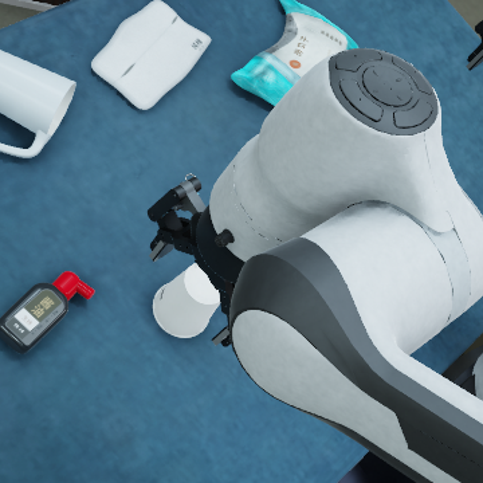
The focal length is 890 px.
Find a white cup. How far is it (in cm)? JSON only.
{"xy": [16, 97], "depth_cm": 106.3}
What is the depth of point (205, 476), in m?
1.029
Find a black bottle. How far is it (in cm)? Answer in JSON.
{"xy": [35, 306], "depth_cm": 99.6}
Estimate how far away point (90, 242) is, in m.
1.092
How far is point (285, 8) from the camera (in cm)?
138.7
